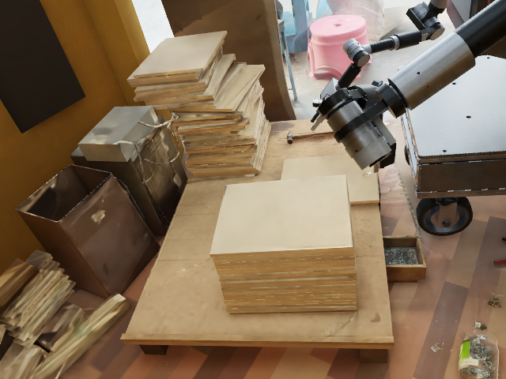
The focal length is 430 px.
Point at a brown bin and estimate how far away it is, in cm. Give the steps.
Pixel: (104, 256)
Edge pixels: (52, 177), (131, 283)
Size in the image = √((131 - 52)² + (283 - 177)²) = 132 px
Physical size ≈ 41.7 cm
Depth = focal length · physical size / size in the image = 430 · 41.7 / 132 = 135.8 cm
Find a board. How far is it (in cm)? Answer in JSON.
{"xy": [205, 79], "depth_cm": 139.1}
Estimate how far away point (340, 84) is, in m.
1.486
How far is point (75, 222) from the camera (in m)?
1.202
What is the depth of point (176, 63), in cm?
142.4
